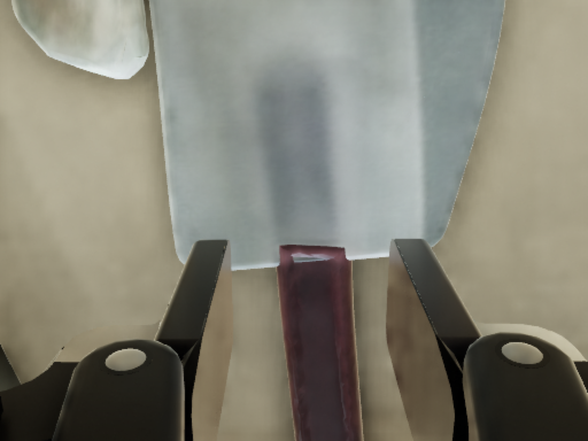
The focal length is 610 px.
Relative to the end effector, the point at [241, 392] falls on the left.
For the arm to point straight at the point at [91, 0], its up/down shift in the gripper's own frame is 50 mm up.
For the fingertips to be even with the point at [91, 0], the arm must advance 19 mm.
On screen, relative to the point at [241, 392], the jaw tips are higher.
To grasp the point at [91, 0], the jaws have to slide left.
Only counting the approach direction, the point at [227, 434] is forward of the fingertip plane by 35 mm.
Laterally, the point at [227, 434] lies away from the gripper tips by 22 mm left.
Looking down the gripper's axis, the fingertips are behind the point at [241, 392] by 34 mm.
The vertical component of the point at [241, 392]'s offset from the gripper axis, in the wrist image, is 48 mm down.
